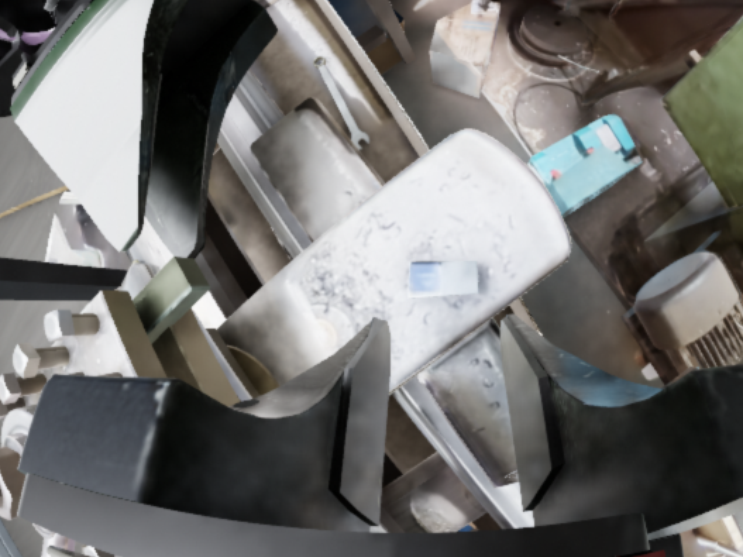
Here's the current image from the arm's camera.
Q: Estimate the left/right move needed to align the gripper with point (x=171, y=192). [cm] Roughly is fine.
A: left by 11
Q: How long is a straight line from the fingertips to point (x=68, y=144) (cm)? Roughly is fine. Just the number.
A: 15
Q: How much does the wrist need to advance for the fingertips to be even with point (x=171, y=192) (cm)? Roughly is fine. Just the number.
A: 5
Q: What forward distance along the gripper's pointing direction separates the fingertips from point (x=152, y=90) (cm)? Roughly is fine. Just the number.
A: 4
